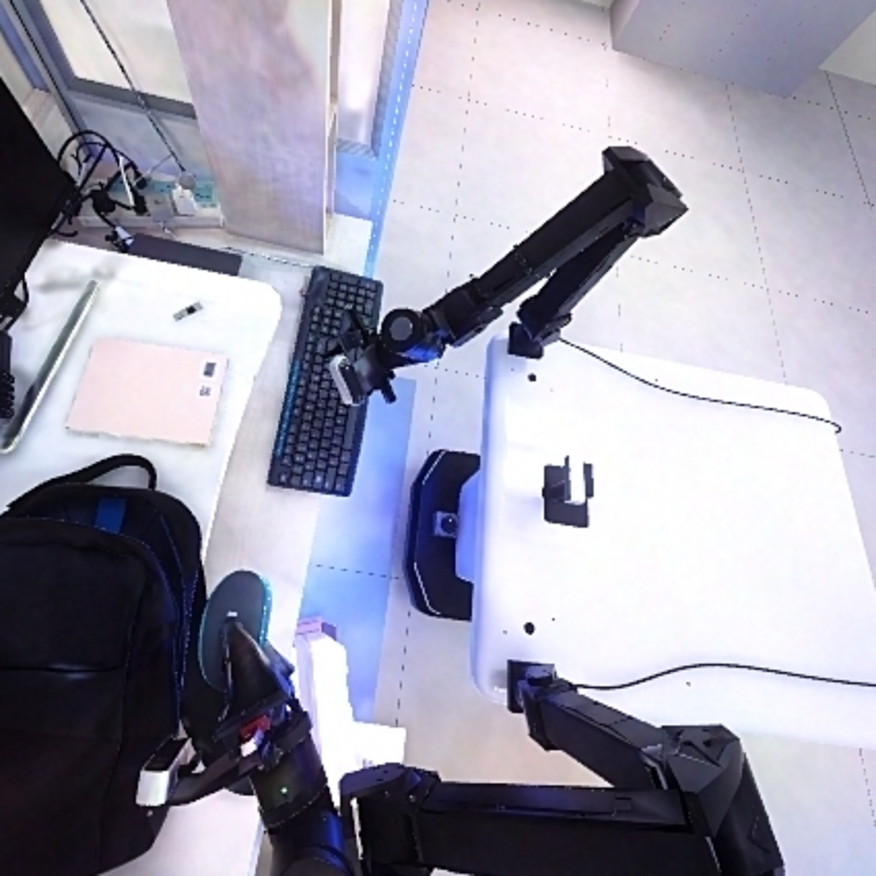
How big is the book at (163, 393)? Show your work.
Physical size ≈ 21.6 cm
Opposite edges: (80, 382), (220, 402)
Apparent size = sqrt((220 - 80)^2 + (402 - 382)^2) = 141 px
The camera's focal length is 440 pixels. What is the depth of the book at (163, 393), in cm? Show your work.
Depth = focal length * physical size / apparent size = 440 * 21.6 / 141 = 67.4 cm
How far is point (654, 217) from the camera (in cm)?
50.2
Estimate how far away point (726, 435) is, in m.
0.914
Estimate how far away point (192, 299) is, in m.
0.787
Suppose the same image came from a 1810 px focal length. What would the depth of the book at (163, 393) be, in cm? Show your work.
Depth = focal length * physical size / apparent size = 1810 * 21.6 / 141 = 277.3 cm
